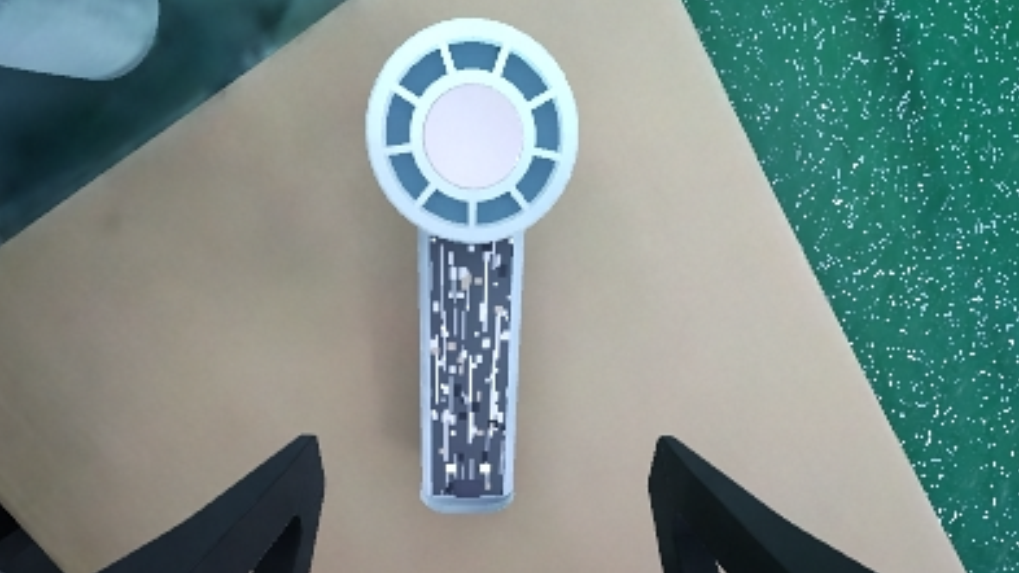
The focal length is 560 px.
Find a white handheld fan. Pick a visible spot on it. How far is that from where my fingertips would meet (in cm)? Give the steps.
Where the fingertips would meet: pixel (488, 460), depth ≈ 11.2 cm
White handheld fan: pixel (470, 195), depth ≈ 14.0 cm
Ahead = object depth - fingertip depth = 14.0 - 11.2 = 2.8 cm
Right of the fingertips ≈ -0.5 cm
Down from the fingertips ≈ -5.9 cm
Straight-line distance = √(ahead² + right² + down²) = √(2.8² + (-0.5)² + (-5.9)²) = 6.5 cm
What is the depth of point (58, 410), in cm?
21.4
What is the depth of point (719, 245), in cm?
21.0
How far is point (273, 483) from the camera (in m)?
0.09
